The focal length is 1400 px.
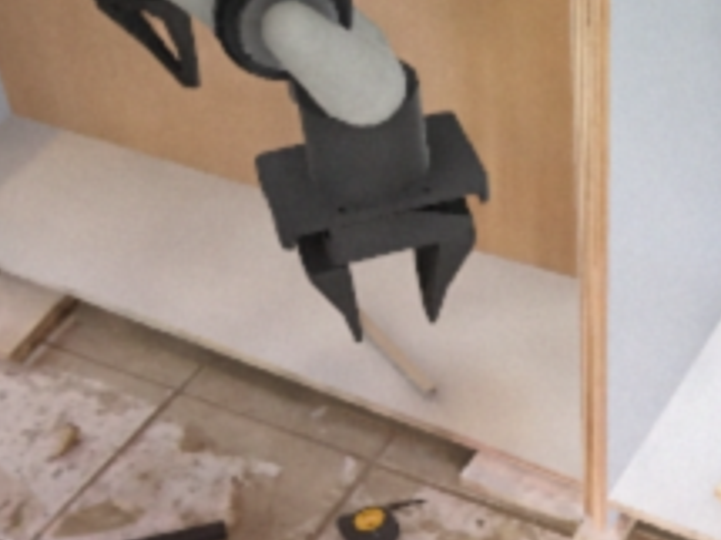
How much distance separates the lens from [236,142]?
204.6 cm

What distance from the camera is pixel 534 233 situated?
1.83 metres

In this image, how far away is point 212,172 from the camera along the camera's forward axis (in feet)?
6.95

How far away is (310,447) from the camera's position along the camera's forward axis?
1.76 meters

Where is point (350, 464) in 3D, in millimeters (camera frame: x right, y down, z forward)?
(-12, 240, 1727)

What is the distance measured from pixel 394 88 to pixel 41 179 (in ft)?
5.28

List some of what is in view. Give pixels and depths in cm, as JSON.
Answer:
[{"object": "board offcut", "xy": [15, 313], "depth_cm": 200.5}]

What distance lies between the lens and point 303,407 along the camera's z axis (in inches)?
71.48

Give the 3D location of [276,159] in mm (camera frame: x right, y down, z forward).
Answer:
(-40, -53, 695)

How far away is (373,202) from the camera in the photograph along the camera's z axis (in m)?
0.66

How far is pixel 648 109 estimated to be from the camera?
4.286ft

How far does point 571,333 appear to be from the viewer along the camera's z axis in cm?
175.3
